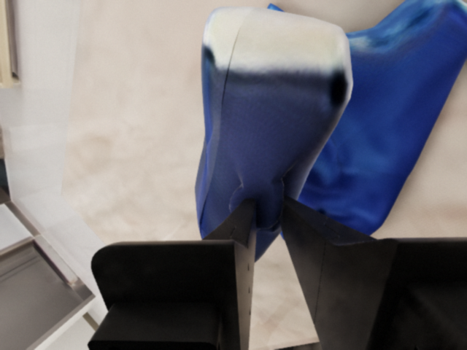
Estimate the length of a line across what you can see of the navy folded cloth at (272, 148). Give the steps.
True size ≈ 12.1 cm
Endpoints: (268, 247), (279, 11)
Apparent size = √((279 - 268)² + (247 - 11)²) = 236 px
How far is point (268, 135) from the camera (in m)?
0.087
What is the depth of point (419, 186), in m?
0.203
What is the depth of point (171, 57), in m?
0.275
